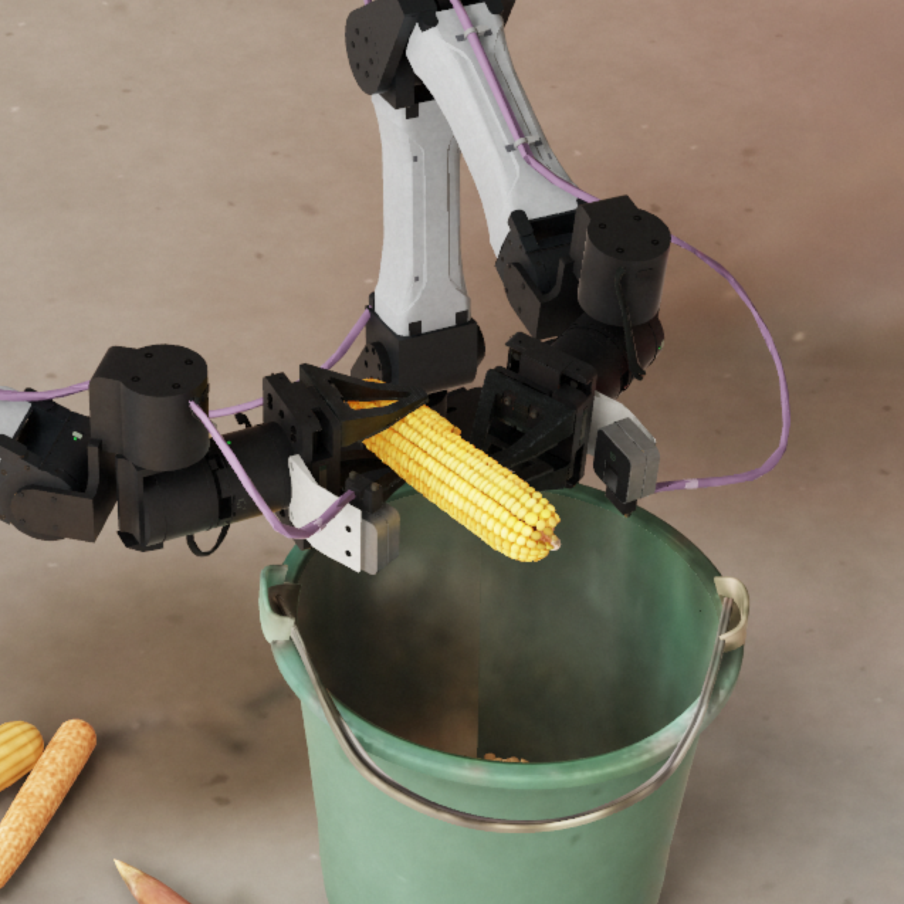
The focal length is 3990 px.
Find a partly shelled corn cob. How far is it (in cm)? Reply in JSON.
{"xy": [524, 528], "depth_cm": 251.4}
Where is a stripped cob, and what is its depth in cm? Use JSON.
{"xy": [41, 796], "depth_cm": 281.9}
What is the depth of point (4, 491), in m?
2.541
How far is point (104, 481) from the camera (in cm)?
253.8
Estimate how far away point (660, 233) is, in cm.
267.4
